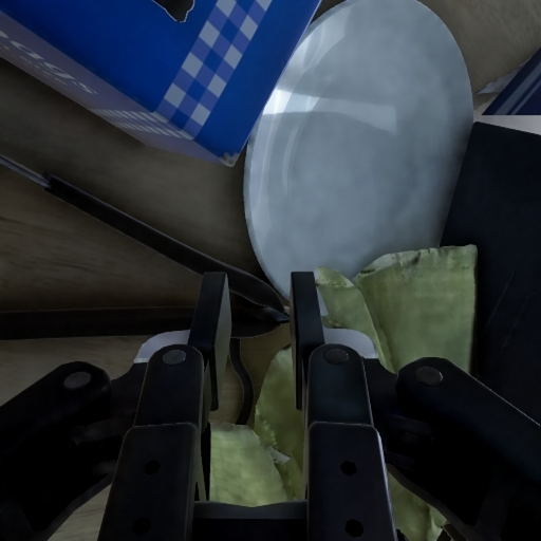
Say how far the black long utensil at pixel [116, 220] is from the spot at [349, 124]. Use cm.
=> 13.8 cm
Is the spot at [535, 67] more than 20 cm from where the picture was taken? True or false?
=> true
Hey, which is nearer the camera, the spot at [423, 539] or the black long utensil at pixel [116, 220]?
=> the black long utensil at pixel [116, 220]
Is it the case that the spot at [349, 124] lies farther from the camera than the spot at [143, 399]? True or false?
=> true
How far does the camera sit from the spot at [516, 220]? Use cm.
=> 25.1 cm
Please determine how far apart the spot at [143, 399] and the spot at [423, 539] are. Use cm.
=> 27.9 cm
